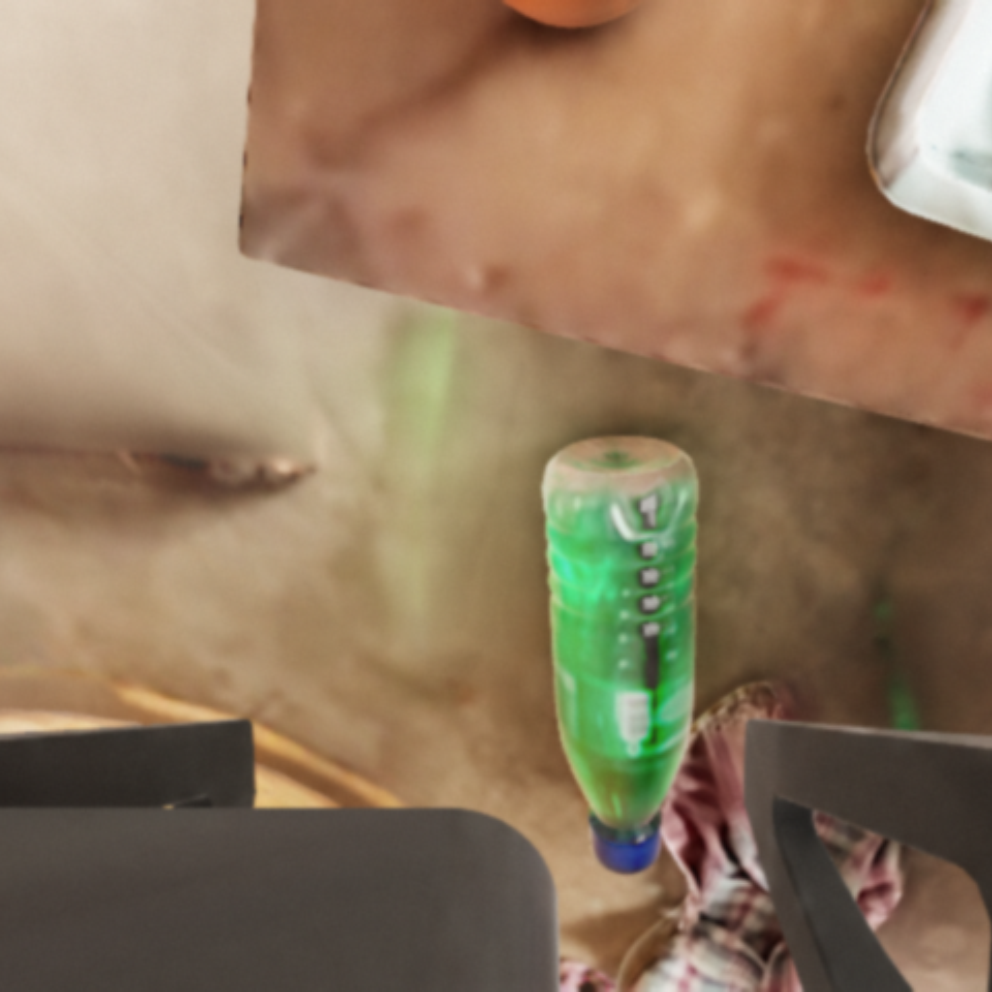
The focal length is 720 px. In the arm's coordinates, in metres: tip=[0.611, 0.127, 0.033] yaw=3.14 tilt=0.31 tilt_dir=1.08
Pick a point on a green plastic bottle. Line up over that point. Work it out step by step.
Green plastic bottle: at (647, 499)
Where the gripper would land: (580, 493)
Error right in the picture ≈ 0.021 m
Error up in the picture ≈ -0.001 m
Picture right, in the arm's axes = (cos(yaw), sin(yaw)) = (cos(3.14), sin(3.14)) = (-1.000, 0.002)
Picture up, in the arm's axes = (-sin(yaw), cos(yaw)) = (-0.002, -1.000)
Move = error right * picture right + error up * picture up = 0.021 * (-1.000, 0.002) + (-0.001) * (-0.002, -1.000) = (-0.021, 0.001) m
New position = tip + move = (0.611, 0.127) + (-0.021, 0.001) = (0.590, 0.128) m
Distance to move = sqrt((-0.021)^2 + 0.001^2) = 0.021 m
Lined up before moving (within 0.02 m)? 0.021 >= 0.02, so no
